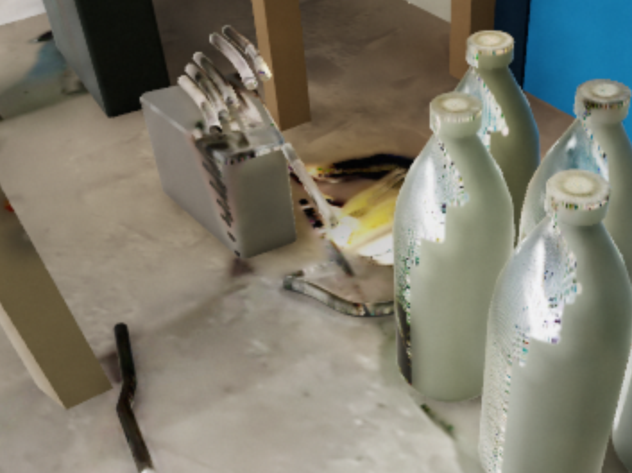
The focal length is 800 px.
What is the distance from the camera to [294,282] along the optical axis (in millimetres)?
760

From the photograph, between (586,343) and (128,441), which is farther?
(128,441)

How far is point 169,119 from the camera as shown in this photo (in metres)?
0.810

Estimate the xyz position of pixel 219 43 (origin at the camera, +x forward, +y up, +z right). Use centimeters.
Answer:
(83.2, 19.8, -10.0)

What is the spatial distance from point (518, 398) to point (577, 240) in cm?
11.6

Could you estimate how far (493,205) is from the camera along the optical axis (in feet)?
1.767

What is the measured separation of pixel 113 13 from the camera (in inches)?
39.22

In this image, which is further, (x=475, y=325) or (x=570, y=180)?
(x=475, y=325)

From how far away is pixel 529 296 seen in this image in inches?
18.23

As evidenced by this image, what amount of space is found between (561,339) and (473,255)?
104 mm

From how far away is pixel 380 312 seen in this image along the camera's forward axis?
72.3 centimetres

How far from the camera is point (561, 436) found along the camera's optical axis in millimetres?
508

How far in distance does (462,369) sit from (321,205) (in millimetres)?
186

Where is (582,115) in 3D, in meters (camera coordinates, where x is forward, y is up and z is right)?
(0.520, 0.078, 0.172)

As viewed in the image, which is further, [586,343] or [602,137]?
[602,137]

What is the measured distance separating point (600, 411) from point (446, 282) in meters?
0.131

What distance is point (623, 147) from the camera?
1.731 ft
